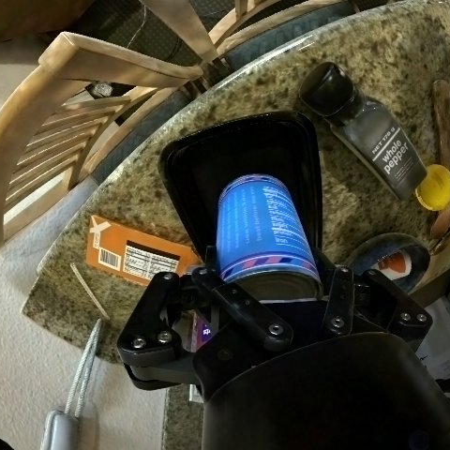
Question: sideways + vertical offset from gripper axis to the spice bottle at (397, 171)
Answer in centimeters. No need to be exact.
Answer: Right: 15 cm and up: 7 cm.

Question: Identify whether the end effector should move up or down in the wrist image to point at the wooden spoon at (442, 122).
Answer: Up.

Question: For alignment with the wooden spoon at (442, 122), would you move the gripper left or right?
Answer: Right.

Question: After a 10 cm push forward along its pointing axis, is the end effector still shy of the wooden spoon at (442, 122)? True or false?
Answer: False.

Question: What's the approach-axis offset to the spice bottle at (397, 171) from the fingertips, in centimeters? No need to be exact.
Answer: Roughly 3 cm.

